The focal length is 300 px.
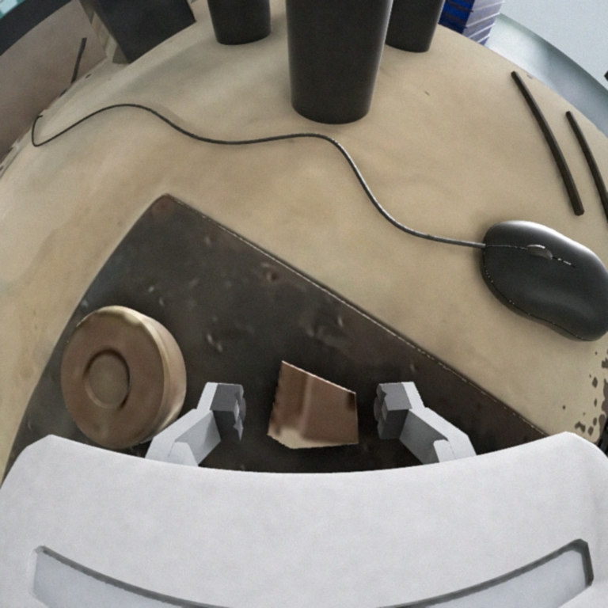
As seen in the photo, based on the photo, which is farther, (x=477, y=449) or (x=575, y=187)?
(x=575, y=187)

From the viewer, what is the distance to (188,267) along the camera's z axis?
15.2 centimetres

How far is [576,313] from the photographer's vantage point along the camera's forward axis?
124 millimetres

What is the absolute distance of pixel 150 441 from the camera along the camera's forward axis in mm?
130

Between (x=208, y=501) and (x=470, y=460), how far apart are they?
0.238 feet

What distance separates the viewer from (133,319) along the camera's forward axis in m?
0.123

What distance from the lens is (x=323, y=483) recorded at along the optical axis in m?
0.068

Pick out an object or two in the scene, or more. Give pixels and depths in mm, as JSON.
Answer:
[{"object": "round brown disc", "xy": [117, 372], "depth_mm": 119}, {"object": "mouse cord", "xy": [415, 233], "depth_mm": 159}, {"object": "long hexagonal bar", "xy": [551, 138], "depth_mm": 181}, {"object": "brown block", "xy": [321, 408], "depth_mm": 119}, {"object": "black mouse", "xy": [521, 264], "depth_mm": 134}]

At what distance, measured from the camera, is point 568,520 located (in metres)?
0.043

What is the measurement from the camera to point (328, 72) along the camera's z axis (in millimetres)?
140

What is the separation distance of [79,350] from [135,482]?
9.1 centimetres

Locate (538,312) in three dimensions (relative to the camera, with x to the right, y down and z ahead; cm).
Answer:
(13.3, 0.5, 13.4)

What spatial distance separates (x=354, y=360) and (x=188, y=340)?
0.269ft

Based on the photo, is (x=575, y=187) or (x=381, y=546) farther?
(x=575, y=187)

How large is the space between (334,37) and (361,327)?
6.14 inches

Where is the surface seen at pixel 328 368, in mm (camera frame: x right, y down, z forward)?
(11, 30, 139)

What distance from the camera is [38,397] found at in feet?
0.435

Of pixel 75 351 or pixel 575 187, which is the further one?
pixel 575 187
